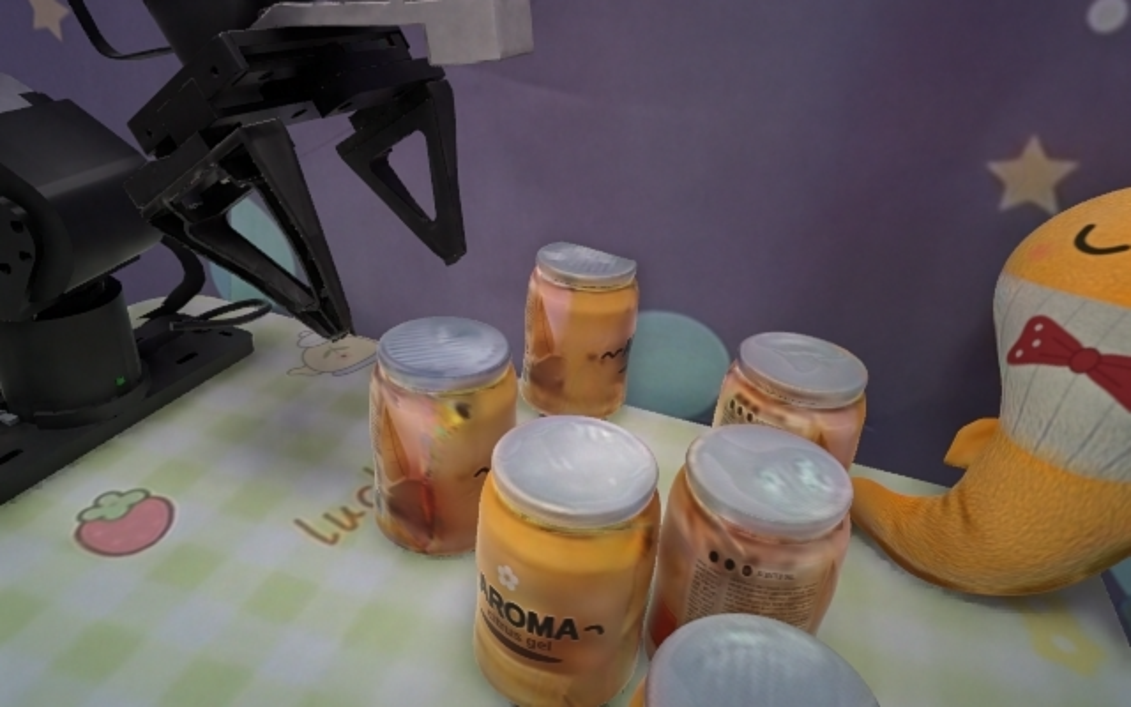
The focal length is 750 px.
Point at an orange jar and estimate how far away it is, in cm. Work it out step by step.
Location: (599, 324)
Edge pixels: (525, 339), (630, 350)
Size in the image = √((630 - 525)² + (350 - 339)²) = 106 px
Real size ≈ 6.1 cm
Distance from the camera = focal length · real size / size in the image = 750 · 6.1 / 106 = 43.2 cm
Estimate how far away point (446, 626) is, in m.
0.301
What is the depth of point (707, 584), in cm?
25.0
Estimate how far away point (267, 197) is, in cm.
24.7
